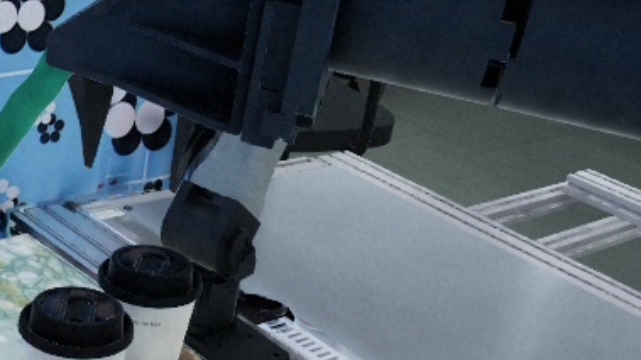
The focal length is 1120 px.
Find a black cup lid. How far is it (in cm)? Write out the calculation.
Position in the image: (71, 332)
Endpoints: (18, 322), (133, 322)
Size in the image = 133 − 18 = 115 px
Physical size ≈ 9.0 cm
Depth = focal length × physical size ÷ size in the image = 1120 × 9.0 ÷ 115 = 87.7 cm
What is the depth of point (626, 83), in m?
0.337
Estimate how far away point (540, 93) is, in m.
0.349
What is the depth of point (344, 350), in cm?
116.1
